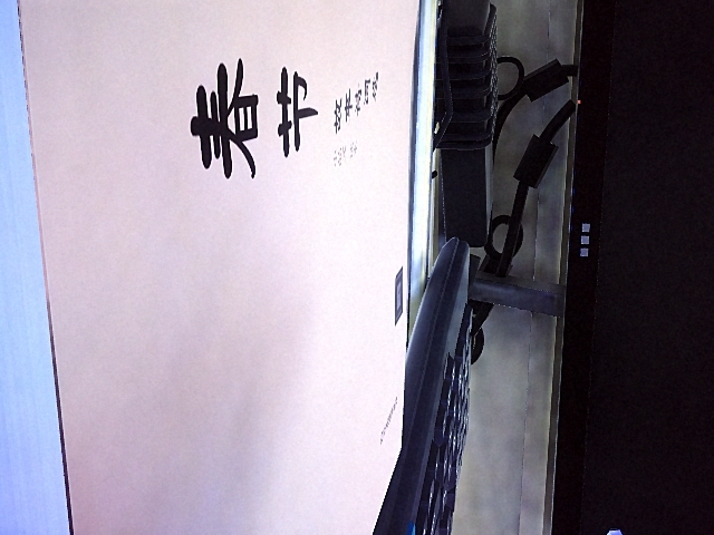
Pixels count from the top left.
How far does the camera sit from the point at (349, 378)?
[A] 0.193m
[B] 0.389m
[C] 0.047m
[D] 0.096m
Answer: A
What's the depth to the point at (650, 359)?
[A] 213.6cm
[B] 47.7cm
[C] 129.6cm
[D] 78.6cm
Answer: B
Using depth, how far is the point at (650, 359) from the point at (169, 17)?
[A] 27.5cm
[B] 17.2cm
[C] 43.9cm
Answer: C
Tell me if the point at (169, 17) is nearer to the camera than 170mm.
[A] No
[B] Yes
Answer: B
